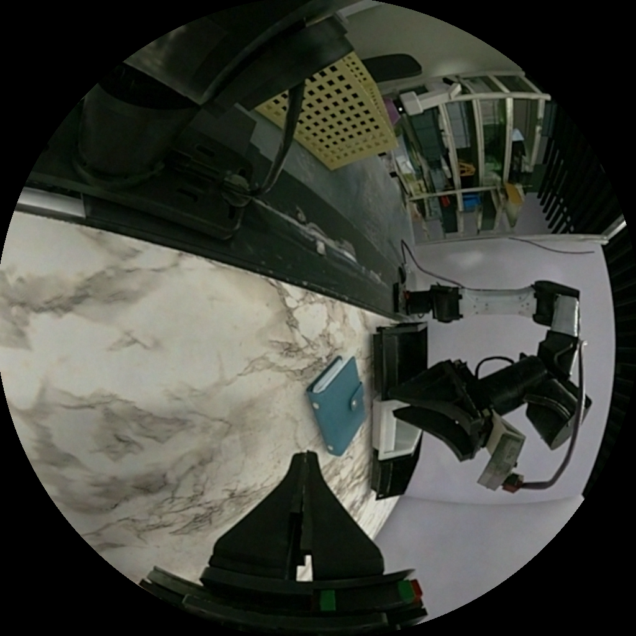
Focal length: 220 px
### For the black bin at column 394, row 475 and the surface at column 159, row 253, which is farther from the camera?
the black bin at column 394, row 475

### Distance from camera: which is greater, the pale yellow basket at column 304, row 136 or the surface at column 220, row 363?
the pale yellow basket at column 304, row 136

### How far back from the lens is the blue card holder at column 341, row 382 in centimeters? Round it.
roughly 24 centimetres

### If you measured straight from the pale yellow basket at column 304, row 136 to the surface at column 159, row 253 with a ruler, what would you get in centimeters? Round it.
roughly 23 centimetres

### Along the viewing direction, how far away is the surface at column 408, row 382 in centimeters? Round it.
roughly 25 centimetres

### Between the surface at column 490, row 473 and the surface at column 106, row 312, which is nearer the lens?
the surface at column 106, row 312

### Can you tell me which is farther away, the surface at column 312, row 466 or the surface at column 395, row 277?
the surface at column 395, row 277

